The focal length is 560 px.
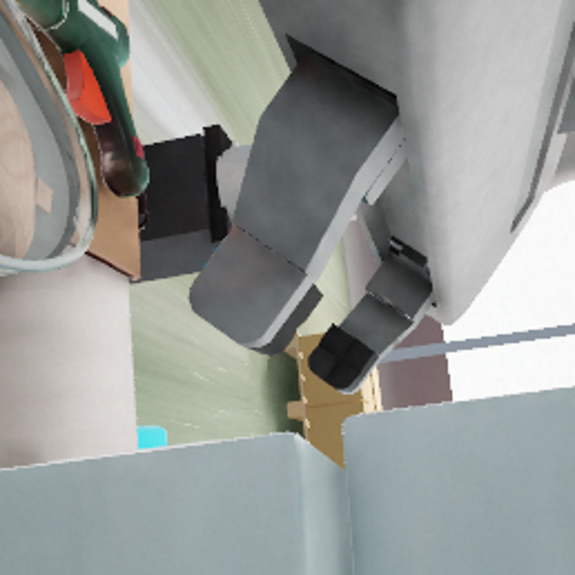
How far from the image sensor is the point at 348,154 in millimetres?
96

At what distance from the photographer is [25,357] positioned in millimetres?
405

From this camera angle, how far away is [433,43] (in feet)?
0.247

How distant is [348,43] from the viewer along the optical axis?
8.6cm

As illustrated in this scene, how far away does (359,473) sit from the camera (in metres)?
0.058

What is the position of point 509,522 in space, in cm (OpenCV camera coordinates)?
(2.2, 2.4, 5.1)

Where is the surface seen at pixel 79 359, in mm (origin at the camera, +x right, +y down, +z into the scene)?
(-156, 63, 459)

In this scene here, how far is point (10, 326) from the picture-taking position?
1.308 feet

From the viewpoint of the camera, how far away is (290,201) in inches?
4.02

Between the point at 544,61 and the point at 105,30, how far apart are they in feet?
1.577

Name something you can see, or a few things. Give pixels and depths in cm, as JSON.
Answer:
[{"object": "green hot glue gun", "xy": [96, 79], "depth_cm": 51.4}]

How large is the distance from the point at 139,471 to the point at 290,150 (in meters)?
0.065

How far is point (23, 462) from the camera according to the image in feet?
1.244

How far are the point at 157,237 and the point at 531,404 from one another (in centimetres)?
76.9
